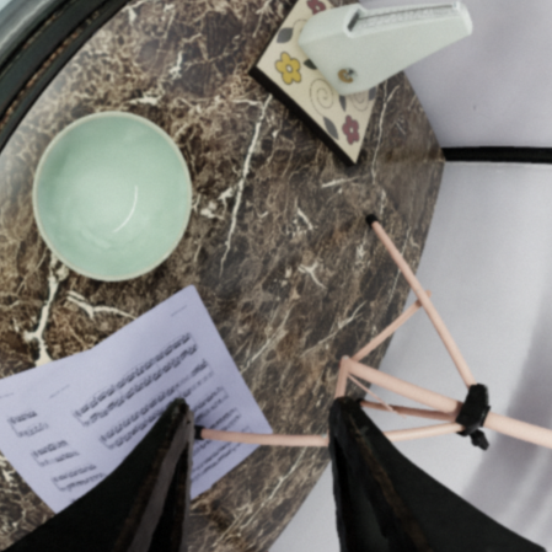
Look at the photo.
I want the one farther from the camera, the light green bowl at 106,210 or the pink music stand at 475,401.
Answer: the pink music stand
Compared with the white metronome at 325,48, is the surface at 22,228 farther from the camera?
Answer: no
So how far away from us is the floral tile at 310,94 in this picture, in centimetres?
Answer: approximately 33.1 centimetres
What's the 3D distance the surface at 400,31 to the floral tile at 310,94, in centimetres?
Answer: approximately 13.6 centimetres
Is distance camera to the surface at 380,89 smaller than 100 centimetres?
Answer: yes
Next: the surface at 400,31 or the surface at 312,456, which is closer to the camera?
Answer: the surface at 400,31
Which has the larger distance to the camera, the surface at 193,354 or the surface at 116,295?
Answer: the surface at 193,354
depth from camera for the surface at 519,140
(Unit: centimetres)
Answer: approximately 55.0 centimetres
